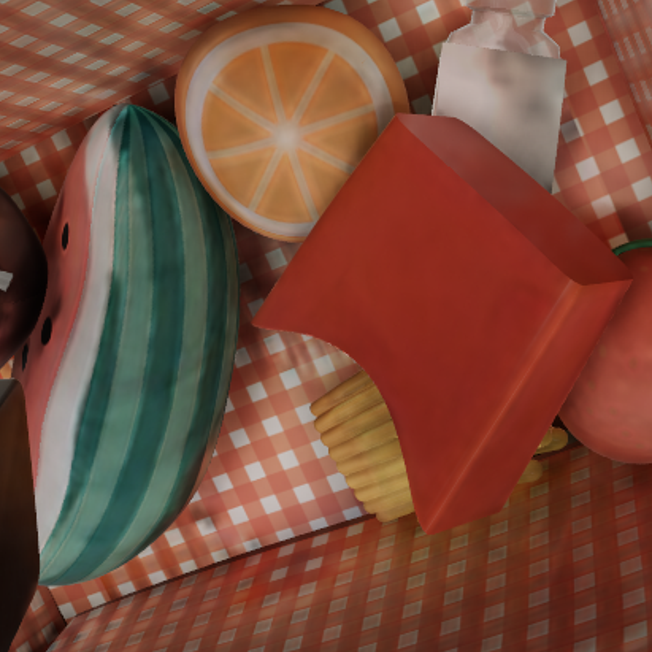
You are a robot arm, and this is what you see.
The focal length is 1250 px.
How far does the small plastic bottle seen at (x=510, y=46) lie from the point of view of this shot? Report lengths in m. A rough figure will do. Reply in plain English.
From where the picture was taken, the small plastic bottle seen at (x=510, y=46) is about 0.29m away.
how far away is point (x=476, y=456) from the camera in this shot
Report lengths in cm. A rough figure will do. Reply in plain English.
Along the camera's viewing axis, point (x=476, y=456) is 27cm out.
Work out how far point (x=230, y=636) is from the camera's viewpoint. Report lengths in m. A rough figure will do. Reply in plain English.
Point (x=230, y=636) appears at a camera distance of 0.32m.
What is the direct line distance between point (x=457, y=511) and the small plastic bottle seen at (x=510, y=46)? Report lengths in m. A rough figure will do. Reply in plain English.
From point (x=457, y=511) to the small plastic bottle seen at (x=510, y=46) it is 0.11m.
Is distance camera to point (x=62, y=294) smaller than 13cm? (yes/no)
no
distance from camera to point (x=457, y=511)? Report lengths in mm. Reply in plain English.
From the lens, point (x=457, y=511) is about 278mm away.
